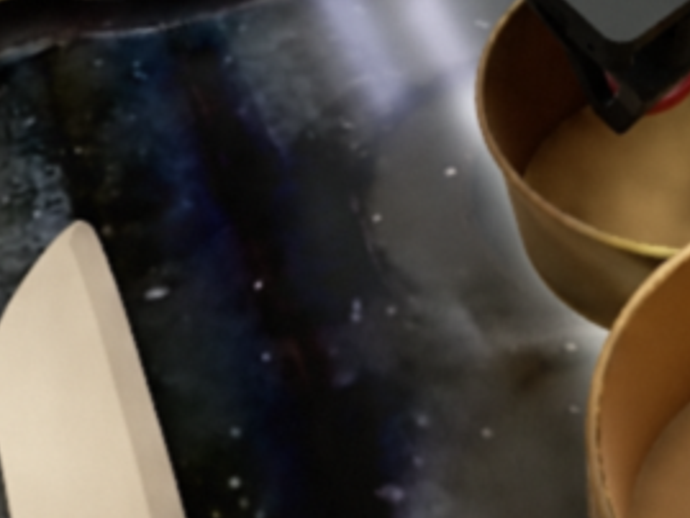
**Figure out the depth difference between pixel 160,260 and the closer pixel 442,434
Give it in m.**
0.063 m

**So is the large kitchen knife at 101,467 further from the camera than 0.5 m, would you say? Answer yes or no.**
no

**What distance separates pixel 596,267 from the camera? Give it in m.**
0.362 m

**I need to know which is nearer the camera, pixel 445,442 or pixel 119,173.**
pixel 445,442

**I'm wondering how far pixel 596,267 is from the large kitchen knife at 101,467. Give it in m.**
0.167 m

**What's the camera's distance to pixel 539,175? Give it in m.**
0.437 m

